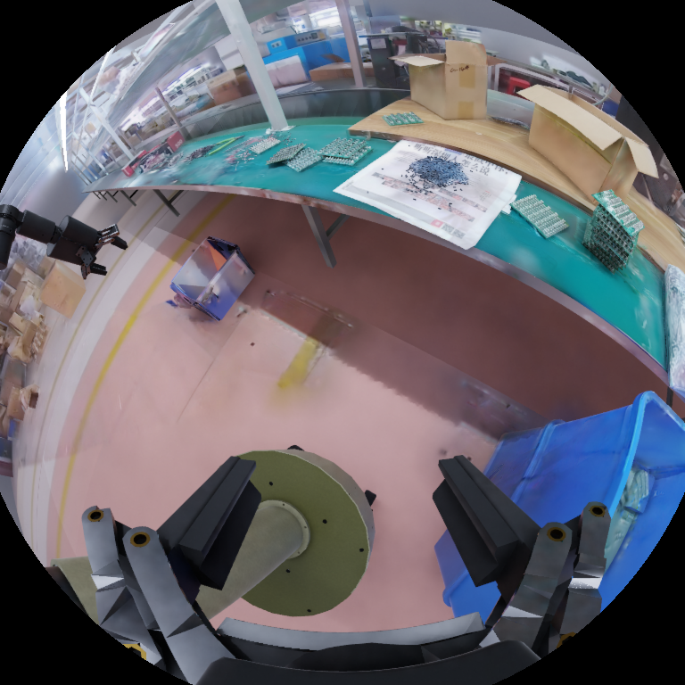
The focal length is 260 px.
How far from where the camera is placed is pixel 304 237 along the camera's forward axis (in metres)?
1.46

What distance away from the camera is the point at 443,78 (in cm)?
33.5

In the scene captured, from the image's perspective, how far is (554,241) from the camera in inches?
11.54

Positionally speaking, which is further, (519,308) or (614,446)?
(519,308)

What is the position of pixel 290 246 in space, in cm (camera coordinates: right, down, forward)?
(-31.3, -57.6, 145.3)

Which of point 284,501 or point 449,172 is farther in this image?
point 284,501

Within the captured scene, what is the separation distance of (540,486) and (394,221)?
0.65 m

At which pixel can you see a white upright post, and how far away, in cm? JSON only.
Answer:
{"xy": [263, 77], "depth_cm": 44.0}

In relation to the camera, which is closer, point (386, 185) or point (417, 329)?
point (386, 185)

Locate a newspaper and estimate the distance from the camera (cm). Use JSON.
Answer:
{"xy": [464, 233], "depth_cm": 32.7}

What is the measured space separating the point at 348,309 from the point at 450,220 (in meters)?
0.88

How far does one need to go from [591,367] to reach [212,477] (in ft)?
4.82

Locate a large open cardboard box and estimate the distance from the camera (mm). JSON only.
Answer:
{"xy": [543, 134], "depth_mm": 302}

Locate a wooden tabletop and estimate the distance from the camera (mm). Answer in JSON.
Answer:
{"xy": [513, 142], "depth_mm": 374}

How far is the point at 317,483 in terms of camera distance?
0.62 m

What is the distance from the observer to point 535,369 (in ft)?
2.99

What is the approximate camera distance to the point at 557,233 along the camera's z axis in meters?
0.30

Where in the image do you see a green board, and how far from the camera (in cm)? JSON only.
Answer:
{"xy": [307, 158], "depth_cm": 49.0}

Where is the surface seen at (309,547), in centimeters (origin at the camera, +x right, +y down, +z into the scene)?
(-9.0, 56.8, 55.4)

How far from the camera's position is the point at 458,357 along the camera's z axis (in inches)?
40.00

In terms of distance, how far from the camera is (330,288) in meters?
1.27

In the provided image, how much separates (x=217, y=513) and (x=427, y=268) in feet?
4.27
